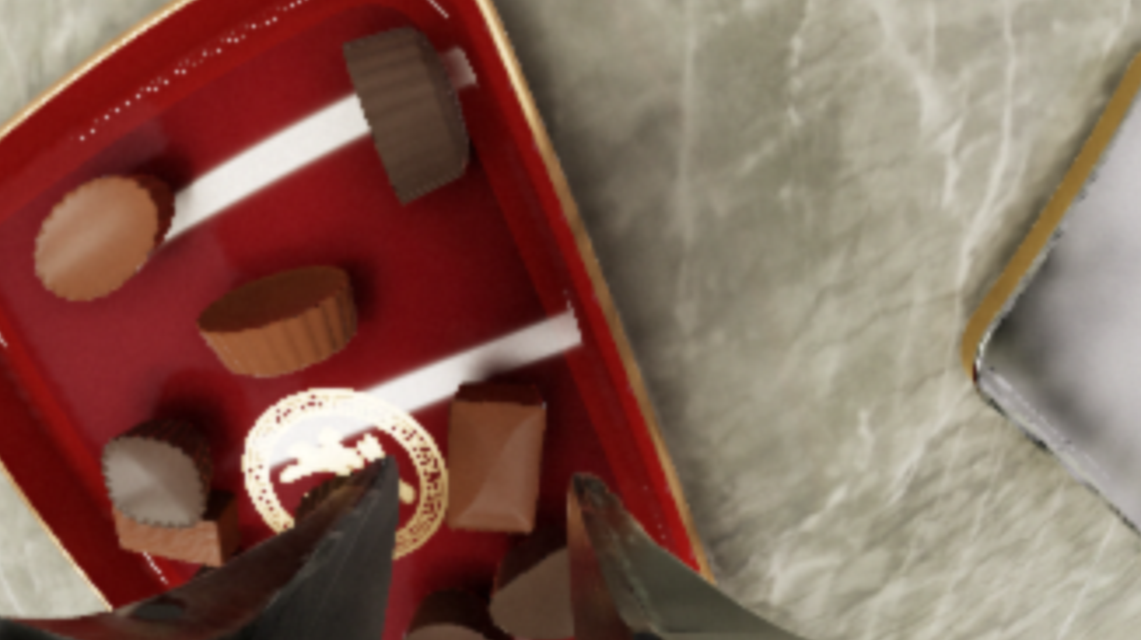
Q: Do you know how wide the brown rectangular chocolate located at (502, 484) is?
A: 2.2 centimeters
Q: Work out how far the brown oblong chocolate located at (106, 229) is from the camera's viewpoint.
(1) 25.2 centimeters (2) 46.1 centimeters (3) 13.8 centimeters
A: 3
